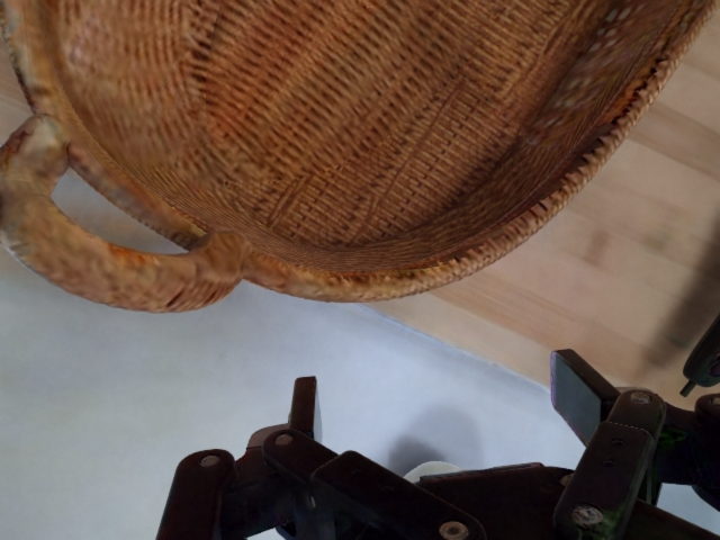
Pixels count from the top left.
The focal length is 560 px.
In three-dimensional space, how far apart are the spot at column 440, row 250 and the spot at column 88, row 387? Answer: 21.5 cm.
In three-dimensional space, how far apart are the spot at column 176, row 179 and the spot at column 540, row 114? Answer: 18.8 cm.
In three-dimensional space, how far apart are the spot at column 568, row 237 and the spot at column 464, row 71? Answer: 10.6 cm.
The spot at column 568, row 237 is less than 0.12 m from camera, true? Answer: No.
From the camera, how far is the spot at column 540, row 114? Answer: 29.1 cm.
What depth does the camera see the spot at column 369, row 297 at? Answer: 23.2 cm.
